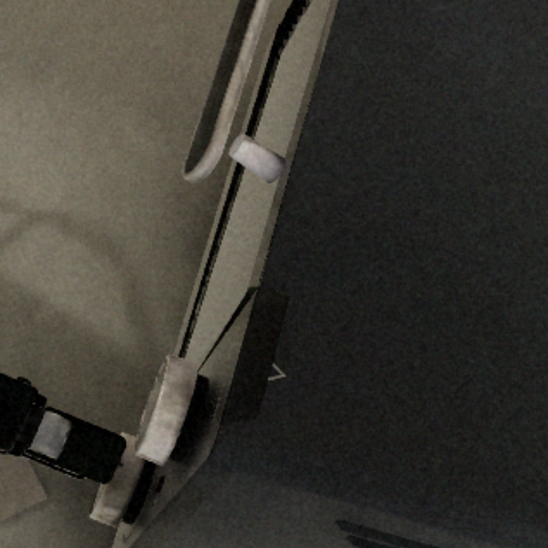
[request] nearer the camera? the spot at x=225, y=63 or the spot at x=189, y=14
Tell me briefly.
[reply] The spot at x=225, y=63, by the look of it.
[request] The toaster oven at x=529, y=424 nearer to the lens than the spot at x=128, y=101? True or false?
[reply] true
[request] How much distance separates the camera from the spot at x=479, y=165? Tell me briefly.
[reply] Its depth is about 45 cm.
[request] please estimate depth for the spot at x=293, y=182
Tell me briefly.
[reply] Depth: 43 cm.
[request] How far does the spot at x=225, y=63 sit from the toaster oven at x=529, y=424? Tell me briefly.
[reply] 19 cm
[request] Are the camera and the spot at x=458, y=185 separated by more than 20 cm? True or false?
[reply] true
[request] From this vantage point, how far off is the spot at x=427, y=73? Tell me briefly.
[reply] Roughly 48 cm.
